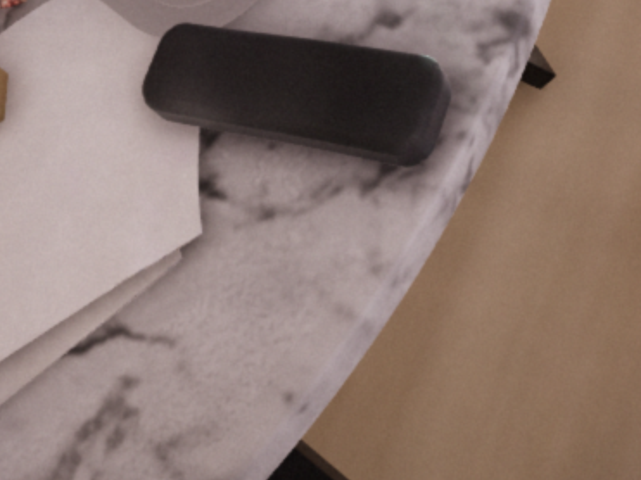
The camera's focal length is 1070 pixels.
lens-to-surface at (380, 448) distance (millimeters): 1143
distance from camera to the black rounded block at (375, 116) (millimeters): 374
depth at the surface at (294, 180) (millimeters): 402
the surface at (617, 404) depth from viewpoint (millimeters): 1060
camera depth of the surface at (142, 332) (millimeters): 406
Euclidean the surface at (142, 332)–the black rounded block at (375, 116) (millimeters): 121
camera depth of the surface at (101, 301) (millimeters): 416
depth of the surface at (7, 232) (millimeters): 439
